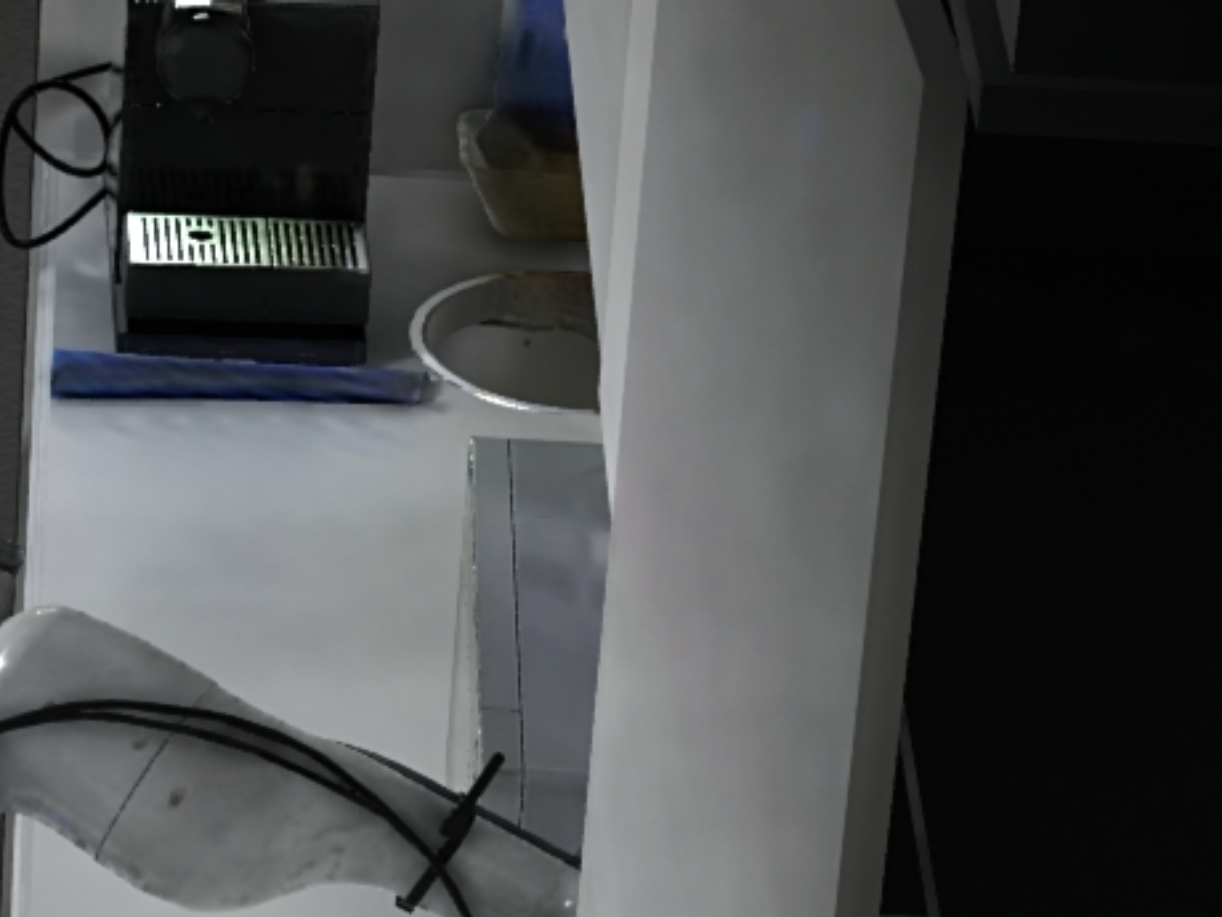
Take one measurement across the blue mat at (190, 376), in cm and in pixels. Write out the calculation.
Physical size ~ 26.0 cm
Edge pixels: (50, 373), (422, 381)
Size in the image = sqrt((422 - 50)**2 + (381 - 373)**2) = 372 px
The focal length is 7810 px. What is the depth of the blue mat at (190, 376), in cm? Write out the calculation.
Depth = focal length * physical size / size in the image = 7810 * 26.0 / 372 = 545.9 cm
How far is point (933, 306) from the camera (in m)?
2.73
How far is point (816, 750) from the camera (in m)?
2.89
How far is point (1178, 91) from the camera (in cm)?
269.3
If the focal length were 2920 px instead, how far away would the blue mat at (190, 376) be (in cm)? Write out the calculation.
Depth = focal length * physical size / size in the image = 2920 * 26.0 / 372 = 204.1 cm
